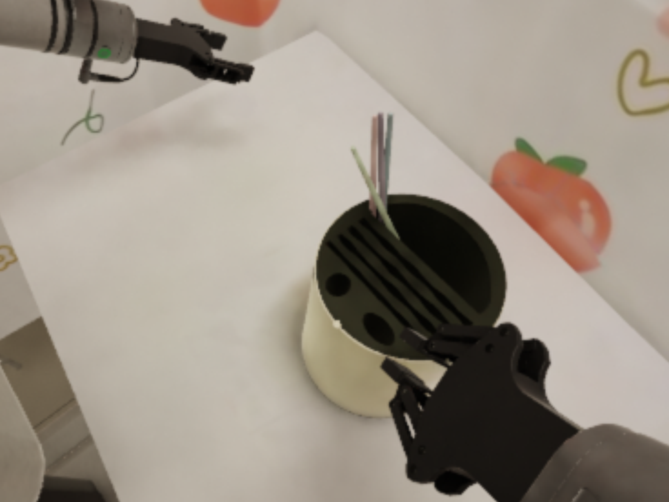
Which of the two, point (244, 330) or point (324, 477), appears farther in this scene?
point (244, 330)

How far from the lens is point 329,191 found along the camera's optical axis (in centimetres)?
65.0

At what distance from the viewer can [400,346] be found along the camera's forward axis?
351mm

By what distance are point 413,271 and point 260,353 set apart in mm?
233

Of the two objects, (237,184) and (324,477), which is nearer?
(324,477)

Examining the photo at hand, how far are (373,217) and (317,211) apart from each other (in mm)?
240

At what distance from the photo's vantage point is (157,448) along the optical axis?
0.478 m

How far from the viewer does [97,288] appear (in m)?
0.561

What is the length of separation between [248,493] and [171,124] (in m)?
0.526

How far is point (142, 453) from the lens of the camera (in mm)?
474

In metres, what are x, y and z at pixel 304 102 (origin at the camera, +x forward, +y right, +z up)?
(0.726, -0.051, 0.225)

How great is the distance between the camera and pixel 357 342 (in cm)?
35.1

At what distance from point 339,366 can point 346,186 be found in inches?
12.02

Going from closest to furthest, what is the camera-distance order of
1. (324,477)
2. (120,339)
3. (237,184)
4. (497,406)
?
(497,406)
(324,477)
(120,339)
(237,184)

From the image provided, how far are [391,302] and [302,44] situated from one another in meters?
0.574

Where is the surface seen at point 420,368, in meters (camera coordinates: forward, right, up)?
(0.360, 0.061, -0.087)

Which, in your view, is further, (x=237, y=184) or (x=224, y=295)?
(x=237, y=184)

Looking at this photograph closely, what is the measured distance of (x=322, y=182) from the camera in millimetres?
657

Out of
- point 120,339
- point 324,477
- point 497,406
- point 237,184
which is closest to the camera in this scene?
point 497,406

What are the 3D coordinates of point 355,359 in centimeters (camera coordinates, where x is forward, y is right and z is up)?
(37.8, 1.4, -8.6)

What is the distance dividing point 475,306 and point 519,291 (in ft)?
0.692

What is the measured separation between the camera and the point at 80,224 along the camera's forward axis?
60.4 centimetres

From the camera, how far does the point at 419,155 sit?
0.686 metres
